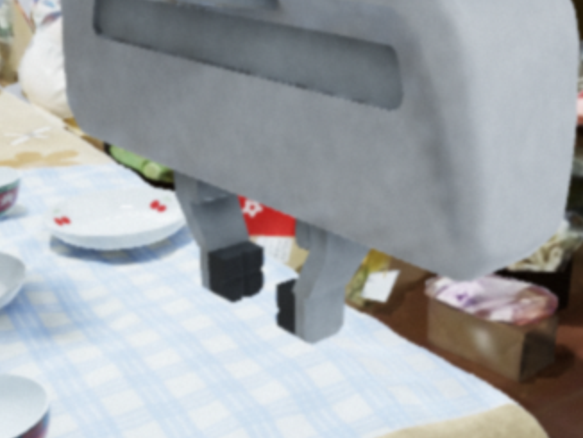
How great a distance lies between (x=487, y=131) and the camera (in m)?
0.187

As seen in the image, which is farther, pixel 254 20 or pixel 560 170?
pixel 254 20

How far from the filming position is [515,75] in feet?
0.629

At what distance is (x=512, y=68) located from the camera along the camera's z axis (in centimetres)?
19.1

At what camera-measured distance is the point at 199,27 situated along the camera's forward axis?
0.264 m

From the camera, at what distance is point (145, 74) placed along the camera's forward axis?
0.288m

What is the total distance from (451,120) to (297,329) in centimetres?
10.7

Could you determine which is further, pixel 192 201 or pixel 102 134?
pixel 102 134

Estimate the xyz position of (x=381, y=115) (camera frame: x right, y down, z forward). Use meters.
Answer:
(0.022, -0.026, 0.211)

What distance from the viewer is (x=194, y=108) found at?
271mm

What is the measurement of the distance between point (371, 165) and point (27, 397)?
1.796ft

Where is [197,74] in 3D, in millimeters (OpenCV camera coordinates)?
(-28, -44, 266)

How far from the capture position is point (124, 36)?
0.298 m

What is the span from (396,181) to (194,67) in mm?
86

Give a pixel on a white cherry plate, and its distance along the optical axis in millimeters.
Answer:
[108, 211], 1200 millimeters

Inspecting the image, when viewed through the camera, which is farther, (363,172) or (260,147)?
(260,147)

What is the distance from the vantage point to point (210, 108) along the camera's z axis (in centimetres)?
26.5
